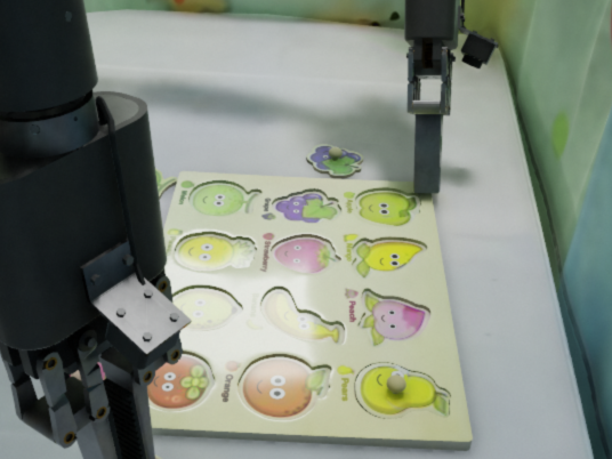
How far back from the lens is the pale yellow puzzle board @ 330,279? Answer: 65.5 cm
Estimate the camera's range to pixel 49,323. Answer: 35.7 cm
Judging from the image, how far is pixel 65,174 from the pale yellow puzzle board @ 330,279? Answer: 34.2 cm
